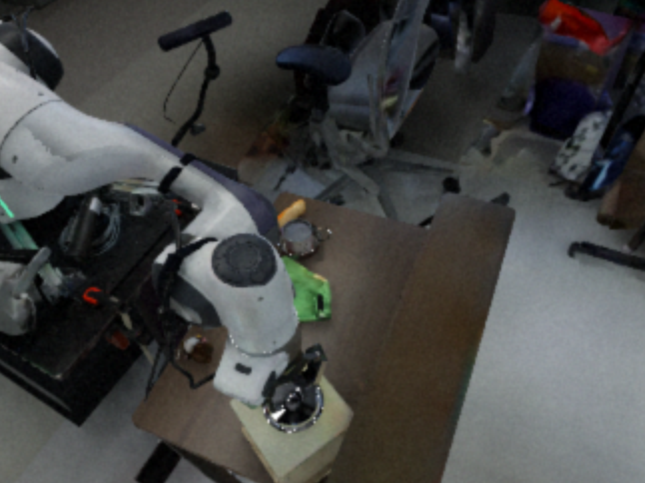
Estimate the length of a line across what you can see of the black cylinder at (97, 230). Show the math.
Physical size ~ 10.4 cm
Endpoints: (70, 218), (116, 239)
Apparent size = sqrt((116 - 70)**2 + (239 - 218)**2) = 51 px
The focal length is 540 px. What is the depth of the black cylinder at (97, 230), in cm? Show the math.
Depth = focal length * physical size / apparent size = 540 * 10.4 / 51 = 110.1 cm
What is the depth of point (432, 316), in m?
0.93
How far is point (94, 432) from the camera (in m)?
1.72
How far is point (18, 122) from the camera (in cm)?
61.6
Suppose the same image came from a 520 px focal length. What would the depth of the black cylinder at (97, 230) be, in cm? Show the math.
Depth = focal length * physical size / apparent size = 520 * 10.4 / 51 = 106.0 cm
